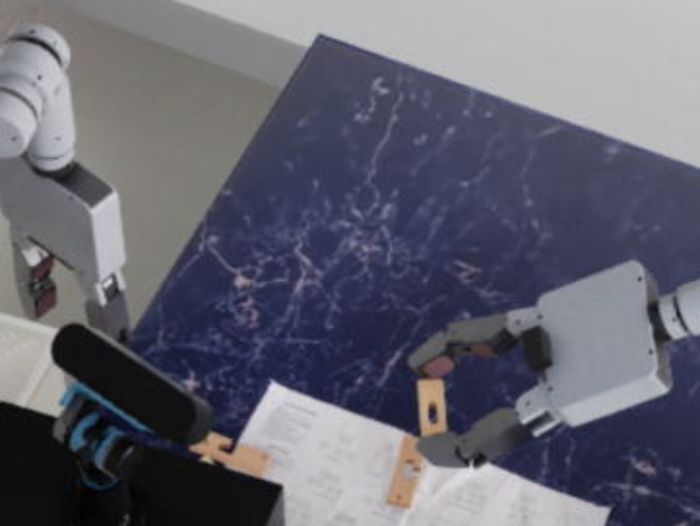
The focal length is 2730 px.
| camera-to-point at [2, 391] distance (centimetres) | 349 |
| depth of the point at [668, 336] (centimetres) | 288 |
| depth of the point at [68, 193] (centimetres) | 282 |
| distance from camera to the point at [561, 519] (centimetres) | 307 |
| the point at [68, 193] / the point at [668, 336] distance (centimetres) | 65 |
